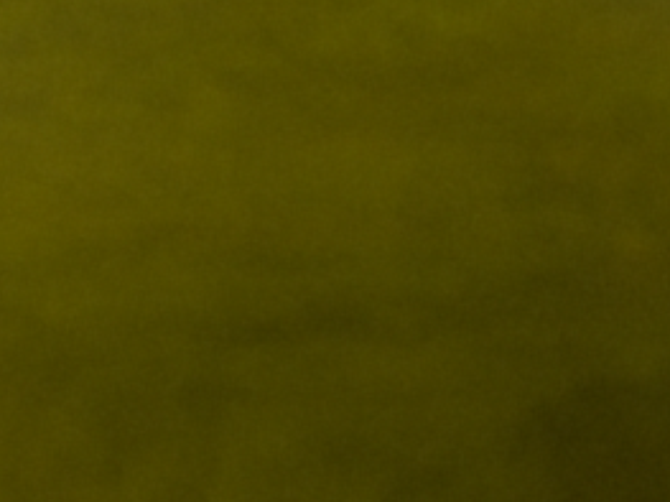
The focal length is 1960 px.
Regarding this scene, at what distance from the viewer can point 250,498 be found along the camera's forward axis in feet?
0.176

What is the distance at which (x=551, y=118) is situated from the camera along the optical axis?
5.5cm

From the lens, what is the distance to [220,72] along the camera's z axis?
0.179 feet

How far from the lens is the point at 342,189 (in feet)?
0.175

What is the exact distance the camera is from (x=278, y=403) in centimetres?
5.3

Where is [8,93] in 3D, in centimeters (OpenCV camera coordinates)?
(-0.9, -0.4, 5.5)

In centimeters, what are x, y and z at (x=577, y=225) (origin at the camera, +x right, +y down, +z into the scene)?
(0.7, -0.1, 5.4)

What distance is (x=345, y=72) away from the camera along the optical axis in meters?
0.055

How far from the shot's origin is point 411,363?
0.053 meters

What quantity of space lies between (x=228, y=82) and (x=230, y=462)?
0.41 inches

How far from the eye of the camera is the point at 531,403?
0.054 metres

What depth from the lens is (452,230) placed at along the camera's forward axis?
54mm

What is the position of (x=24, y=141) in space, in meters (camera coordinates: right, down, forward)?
(-0.008, -0.003, 0.054)
